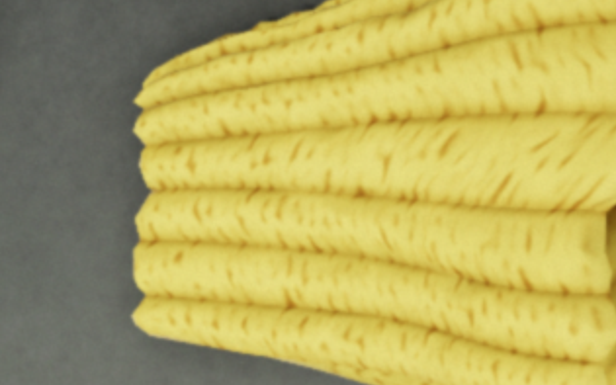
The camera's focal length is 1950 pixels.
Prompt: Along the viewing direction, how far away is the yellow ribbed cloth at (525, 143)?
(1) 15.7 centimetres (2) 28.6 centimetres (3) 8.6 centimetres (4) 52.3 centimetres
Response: 4

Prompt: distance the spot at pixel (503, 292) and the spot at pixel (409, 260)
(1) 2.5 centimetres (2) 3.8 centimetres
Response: 2

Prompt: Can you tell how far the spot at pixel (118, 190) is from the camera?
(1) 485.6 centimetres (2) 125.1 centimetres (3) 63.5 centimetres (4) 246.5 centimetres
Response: 3

